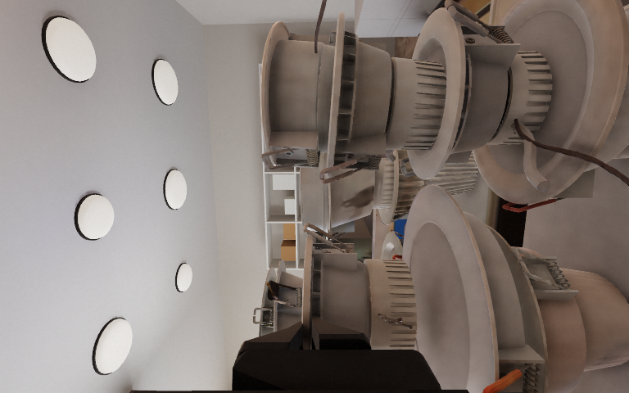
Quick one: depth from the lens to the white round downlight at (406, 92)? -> 6.4 inches.
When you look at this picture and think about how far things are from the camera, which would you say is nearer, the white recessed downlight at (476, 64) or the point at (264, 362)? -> The point at (264, 362).
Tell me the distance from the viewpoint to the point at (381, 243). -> 26.5 inches.
